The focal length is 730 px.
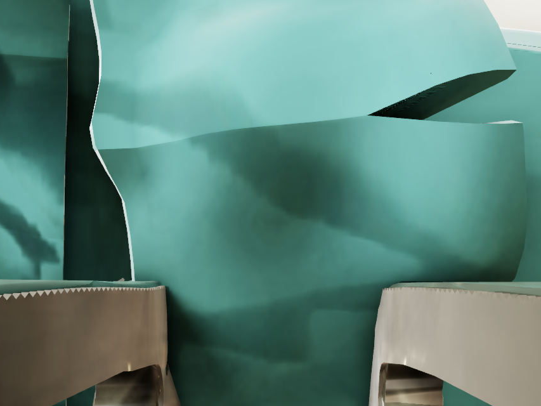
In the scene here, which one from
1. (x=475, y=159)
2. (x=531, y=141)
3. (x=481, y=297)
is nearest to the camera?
(x=481, y=297)

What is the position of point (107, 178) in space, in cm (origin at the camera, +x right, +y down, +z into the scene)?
(-2.7, -0.4, 12.2)

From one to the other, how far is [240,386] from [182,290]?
1.4 cm

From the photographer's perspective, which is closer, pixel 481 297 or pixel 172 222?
pixel 481 297

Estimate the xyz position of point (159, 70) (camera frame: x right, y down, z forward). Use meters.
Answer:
(-0.013, -0.016, 0.086)

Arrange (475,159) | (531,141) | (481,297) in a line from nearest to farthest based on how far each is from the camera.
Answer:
(481,297), (475,159), (531,141)

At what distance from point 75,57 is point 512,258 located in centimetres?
7.9

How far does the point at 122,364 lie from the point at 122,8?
4.7cm

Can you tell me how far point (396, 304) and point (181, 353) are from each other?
28 mm

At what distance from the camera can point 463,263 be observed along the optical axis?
7.1 centimetres

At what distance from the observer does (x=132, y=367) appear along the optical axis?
6.8 cm

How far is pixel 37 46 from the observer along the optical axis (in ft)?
0.333

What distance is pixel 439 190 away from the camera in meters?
0.070

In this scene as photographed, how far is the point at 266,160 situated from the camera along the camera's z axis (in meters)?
0.076

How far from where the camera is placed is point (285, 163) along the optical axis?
0.249 ft

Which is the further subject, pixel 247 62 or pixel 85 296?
pixel 247 62

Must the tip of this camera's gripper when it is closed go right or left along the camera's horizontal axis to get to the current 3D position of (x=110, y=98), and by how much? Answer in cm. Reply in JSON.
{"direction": "left", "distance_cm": 1.9}

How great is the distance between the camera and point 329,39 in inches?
3.04

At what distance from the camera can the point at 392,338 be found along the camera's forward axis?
2.90 inches

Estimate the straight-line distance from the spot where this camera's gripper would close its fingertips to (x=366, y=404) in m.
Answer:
0.015

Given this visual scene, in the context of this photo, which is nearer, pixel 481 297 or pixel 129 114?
pixel 481 297

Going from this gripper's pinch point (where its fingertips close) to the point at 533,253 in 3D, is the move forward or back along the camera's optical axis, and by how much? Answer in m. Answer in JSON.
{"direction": "forward", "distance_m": 0.032}

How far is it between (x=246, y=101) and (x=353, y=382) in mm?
36

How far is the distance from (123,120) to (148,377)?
0.096 ft

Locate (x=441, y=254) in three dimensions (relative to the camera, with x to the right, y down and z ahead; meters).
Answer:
(0.017, 0.005, 0.071)

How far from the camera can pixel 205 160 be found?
7.8 centimetres

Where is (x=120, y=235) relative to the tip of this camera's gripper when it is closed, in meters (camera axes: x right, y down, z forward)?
(-0.025, -0.011, 0.031)
